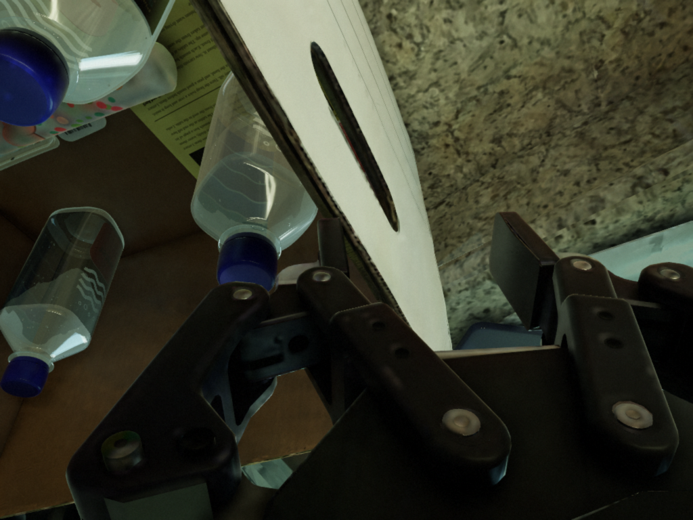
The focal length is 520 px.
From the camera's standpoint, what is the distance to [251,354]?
0.386 ft

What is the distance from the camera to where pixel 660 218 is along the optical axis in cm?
38.8

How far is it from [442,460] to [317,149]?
4.85 inches

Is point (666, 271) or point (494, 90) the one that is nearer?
point (666, 271)

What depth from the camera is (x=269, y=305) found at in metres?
0.12

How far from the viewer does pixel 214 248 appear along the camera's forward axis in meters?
0.51

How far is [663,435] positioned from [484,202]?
16.64 inches

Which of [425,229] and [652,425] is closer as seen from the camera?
[652,425]

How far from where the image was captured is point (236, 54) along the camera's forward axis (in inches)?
5.61

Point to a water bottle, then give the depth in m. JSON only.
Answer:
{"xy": [51, 298], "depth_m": 0.424}

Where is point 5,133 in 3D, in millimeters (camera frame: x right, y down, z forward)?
(-242, -90, 371)

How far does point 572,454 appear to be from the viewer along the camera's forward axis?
0.08 m

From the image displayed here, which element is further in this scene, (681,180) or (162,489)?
(681,180)

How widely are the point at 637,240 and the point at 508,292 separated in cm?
29.0

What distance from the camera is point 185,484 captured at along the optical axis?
0.07 metres

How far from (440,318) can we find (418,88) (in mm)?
212

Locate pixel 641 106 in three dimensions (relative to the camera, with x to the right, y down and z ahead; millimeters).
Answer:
(241, -125, 427)

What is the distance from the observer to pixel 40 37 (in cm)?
18.7
